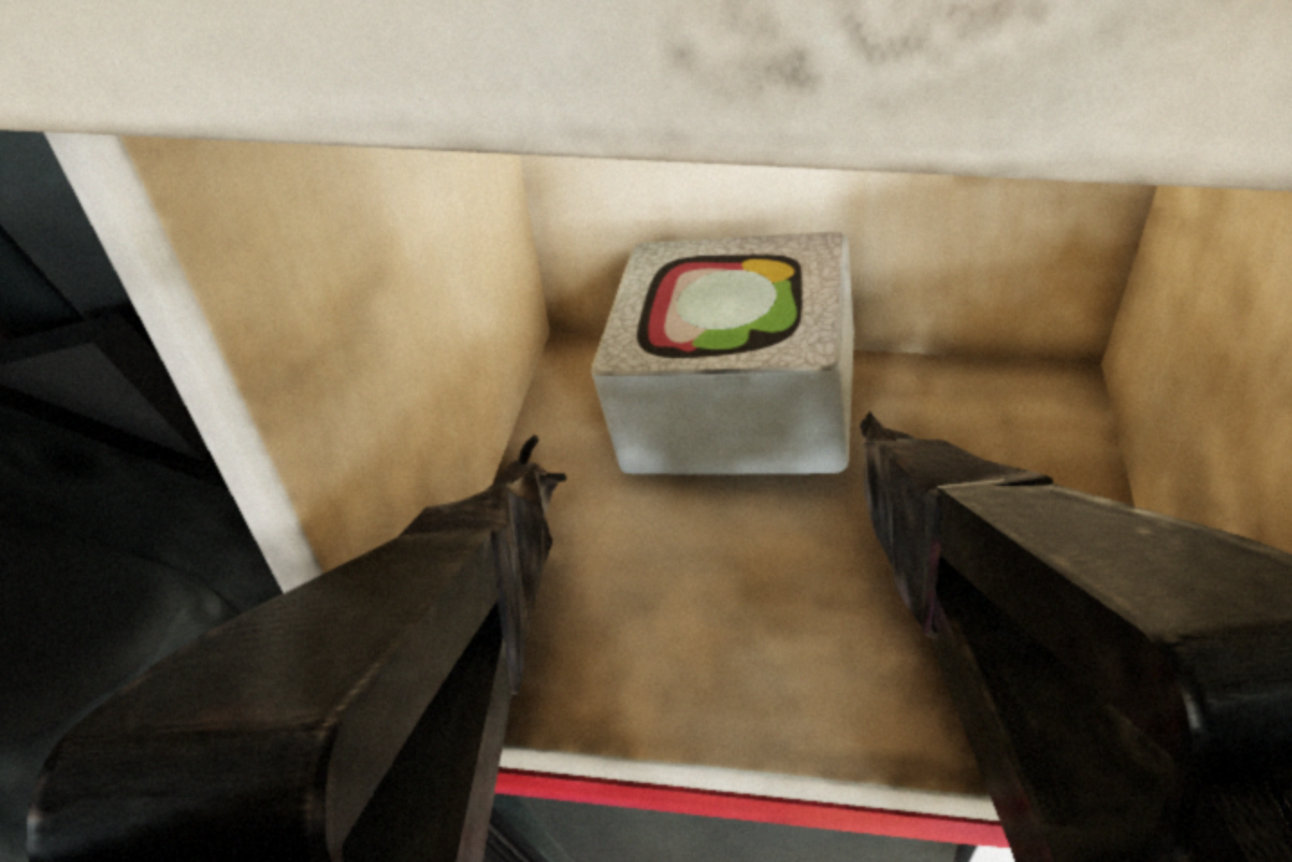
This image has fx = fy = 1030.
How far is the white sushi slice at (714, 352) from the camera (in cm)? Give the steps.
True span ≈ 3.9 cm
Opposite edges: (597, 352), (852, 352)
Span in the image = 852 - 597 = 255 px
Distance = focal length * true span / span in the image = 1030 * 3.9 / 255 = 15.8 cm
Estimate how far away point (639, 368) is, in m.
0.151
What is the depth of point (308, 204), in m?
0.103
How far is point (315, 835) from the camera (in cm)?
7.0
